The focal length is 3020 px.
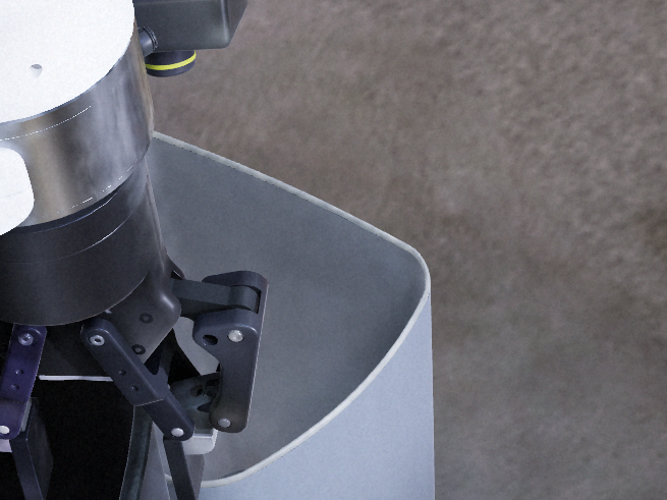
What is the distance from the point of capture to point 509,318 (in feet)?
6.54

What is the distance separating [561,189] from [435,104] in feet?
0.44

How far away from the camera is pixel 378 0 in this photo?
2.25 metres

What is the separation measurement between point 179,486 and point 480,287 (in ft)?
2.98

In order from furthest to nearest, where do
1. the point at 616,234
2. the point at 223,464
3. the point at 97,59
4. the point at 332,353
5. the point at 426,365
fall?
the point at 616,234, the point at 223,464, the point at 332,353, the point at 426,365, the point at 97,59

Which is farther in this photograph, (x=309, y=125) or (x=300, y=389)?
(x=309, y=125)

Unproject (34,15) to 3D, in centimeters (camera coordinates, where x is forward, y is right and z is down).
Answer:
(93.2, -9.2, -7.2)

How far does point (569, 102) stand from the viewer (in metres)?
2.13

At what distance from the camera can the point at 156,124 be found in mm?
2195

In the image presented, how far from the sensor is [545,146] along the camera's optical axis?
210.4cm

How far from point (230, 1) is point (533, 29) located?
115.2cm

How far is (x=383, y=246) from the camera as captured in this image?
1631mm

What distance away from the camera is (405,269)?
162.6 cm

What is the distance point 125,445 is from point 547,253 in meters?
0.80

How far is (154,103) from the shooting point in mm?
2213

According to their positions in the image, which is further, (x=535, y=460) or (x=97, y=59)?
(x=535, y=460)

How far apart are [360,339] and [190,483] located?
582mm

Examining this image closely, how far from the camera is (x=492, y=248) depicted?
2.04 m

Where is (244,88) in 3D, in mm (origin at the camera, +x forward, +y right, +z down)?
(2206, -65, -118)

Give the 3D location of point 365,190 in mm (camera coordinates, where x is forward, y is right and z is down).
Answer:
(2105, 22, -41)

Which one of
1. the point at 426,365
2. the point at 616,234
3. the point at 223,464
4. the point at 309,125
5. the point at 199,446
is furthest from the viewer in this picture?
the point at 309,125

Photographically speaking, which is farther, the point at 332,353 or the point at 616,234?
the point at 616,234

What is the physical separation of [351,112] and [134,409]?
1000 millimetres
